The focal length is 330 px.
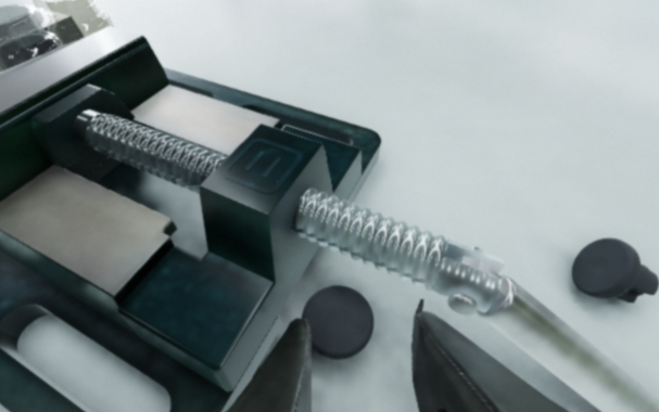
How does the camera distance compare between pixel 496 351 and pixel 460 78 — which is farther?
pixel 460 78

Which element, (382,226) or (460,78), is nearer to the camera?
(382,226)

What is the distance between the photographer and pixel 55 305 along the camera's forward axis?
0.314ft

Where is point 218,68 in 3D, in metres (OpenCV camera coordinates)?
(-0.064, -0.080, 0.193)

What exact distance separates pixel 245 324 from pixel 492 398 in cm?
5.4

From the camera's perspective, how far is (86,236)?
0.089 m

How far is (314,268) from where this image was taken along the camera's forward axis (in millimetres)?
113

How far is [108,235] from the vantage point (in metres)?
0.090

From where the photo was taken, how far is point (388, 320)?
0.102 metres

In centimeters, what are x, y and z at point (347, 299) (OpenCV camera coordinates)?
(0.5, 2.5, 9.0)

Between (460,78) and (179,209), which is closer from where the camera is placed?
(179,209)

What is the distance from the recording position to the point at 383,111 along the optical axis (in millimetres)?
167

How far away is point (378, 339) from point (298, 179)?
0.055m

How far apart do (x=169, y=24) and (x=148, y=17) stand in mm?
22

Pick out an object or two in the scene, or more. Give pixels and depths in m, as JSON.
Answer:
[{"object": "black rubber stopper", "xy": [349, 321], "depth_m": 0.087}, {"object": "clear glass vial", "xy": [22, 28], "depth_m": 0.105}, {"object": "black bench vise", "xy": [54, 209], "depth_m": 0.095}]

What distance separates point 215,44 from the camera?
0.693 feet

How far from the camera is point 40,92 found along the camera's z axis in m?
0.100
